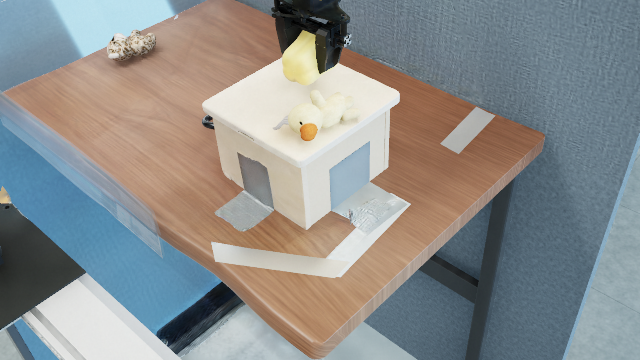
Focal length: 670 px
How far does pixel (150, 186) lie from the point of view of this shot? approx. 0.762 metres
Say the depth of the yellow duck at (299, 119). approx. 0.630 metres
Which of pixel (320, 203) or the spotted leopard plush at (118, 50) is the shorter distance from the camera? pixel (320, 203)
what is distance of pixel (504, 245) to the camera approx. 0.928 metres
